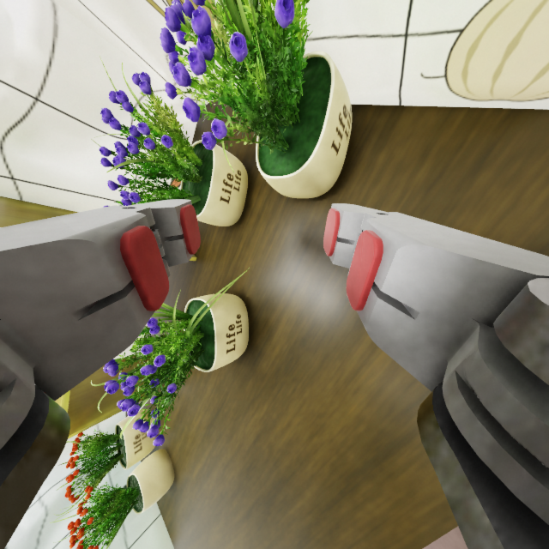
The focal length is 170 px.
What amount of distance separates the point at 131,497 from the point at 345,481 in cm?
50.5

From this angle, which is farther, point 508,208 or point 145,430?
point 145,430

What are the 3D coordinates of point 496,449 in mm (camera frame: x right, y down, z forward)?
(33, 26, 25)

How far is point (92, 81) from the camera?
0.757 ft

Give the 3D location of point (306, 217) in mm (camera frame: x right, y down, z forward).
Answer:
(43, -76, 226)

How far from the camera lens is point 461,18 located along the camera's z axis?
0.100 metres

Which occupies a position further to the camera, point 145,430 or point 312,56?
point 145,430

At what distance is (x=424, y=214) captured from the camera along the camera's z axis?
0.163 meters

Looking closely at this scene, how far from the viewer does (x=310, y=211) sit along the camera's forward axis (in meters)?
0.223

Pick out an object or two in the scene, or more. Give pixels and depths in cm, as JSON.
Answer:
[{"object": "red flowered plant", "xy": [159, 472], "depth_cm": 41.0}, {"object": "purple flowered plant", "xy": [296, 112], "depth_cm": 15.0}]

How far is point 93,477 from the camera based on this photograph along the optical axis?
1.292 ft

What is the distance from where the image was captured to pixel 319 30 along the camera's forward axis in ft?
0.455

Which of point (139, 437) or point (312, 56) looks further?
point (139, 437)

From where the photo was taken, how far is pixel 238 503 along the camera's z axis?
0.308 metres

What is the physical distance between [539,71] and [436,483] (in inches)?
13.13

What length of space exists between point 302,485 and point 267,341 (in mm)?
201

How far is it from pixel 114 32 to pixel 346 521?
665 mm

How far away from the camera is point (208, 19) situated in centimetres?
8.1
